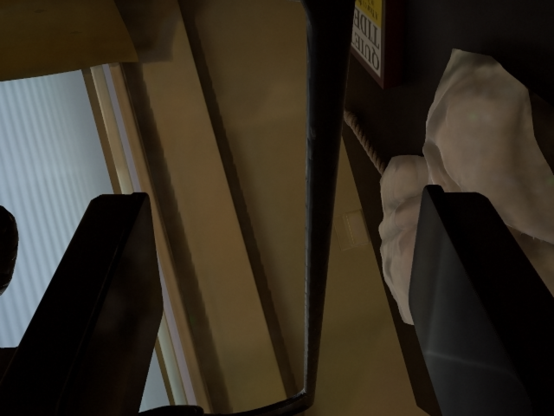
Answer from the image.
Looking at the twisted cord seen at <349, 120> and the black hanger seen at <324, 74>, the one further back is the twisted cord.
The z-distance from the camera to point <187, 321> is 103.5 centimeters.
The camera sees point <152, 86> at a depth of 112.2 centimeters.
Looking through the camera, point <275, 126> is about 117.2 centimeters away.
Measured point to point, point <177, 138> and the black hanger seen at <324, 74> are 105.8 centimeters apart.
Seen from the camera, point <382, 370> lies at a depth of 114.1 centimeters.
